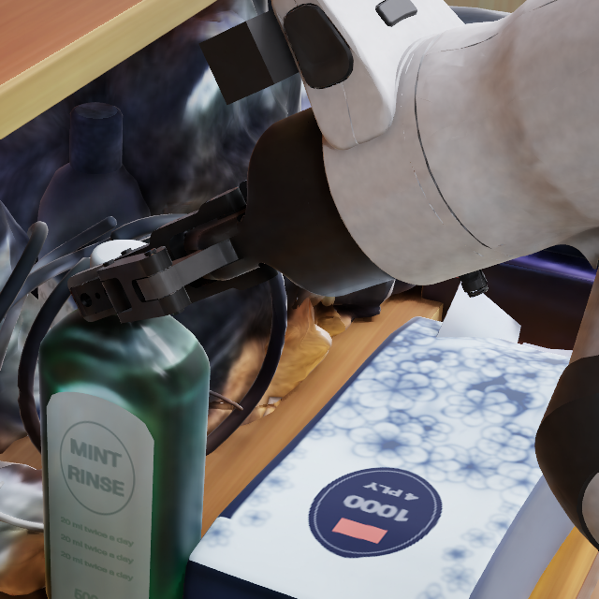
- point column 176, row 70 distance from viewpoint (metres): 0.985
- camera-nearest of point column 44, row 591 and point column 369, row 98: point column 369, row 98
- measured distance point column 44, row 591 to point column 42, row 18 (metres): 0.360
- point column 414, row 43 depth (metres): 0.648
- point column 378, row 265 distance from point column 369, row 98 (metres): 0.065
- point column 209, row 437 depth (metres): 1.014
